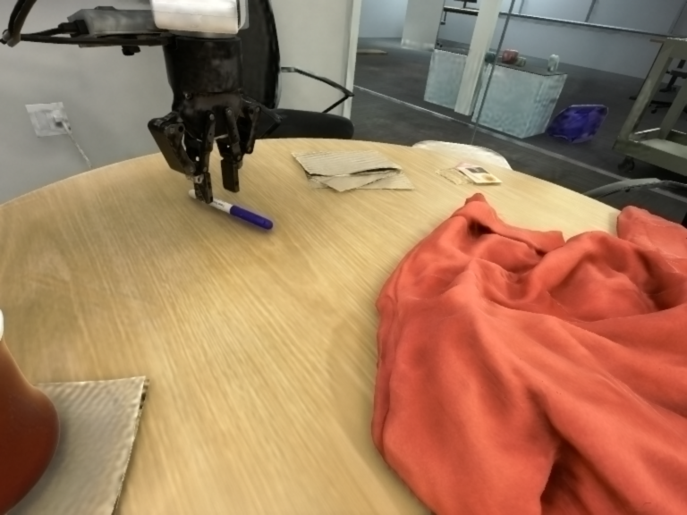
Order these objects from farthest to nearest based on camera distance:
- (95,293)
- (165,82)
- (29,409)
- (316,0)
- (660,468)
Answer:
(316,0)
(165,82)
(95,293)
(29,409)
(660,468)

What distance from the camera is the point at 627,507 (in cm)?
18.3

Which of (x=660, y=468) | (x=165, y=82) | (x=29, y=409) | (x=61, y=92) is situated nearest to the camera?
(x=660, y=468)

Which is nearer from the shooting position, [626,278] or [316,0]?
[626,278]

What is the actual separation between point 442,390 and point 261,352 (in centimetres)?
15.3

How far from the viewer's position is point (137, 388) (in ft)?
0.898

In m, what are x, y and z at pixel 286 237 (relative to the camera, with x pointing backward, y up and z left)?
(-0.462, 0.024, 0.067)

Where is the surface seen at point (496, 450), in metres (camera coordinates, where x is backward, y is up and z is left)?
(-0.202, -0.099, -0.079)

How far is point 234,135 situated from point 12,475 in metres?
0.354

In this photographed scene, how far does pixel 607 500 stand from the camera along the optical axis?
191mm

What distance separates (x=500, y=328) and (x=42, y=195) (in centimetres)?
54.8

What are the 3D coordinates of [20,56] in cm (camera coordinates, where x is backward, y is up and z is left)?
(-131.6, 67.3, 108.4)

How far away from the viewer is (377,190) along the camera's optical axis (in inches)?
23.21

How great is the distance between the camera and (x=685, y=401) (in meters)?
0.241

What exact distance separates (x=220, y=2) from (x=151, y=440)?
0.326 meters

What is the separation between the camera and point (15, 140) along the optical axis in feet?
4.645

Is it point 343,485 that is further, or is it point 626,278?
point 626,278

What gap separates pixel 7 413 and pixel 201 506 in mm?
111

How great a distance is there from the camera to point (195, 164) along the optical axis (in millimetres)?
426

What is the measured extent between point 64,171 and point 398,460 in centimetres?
181.0

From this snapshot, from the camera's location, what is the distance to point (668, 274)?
0.350 metres

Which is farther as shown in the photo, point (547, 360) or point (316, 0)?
point (316, 0)

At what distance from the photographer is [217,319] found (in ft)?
1.128
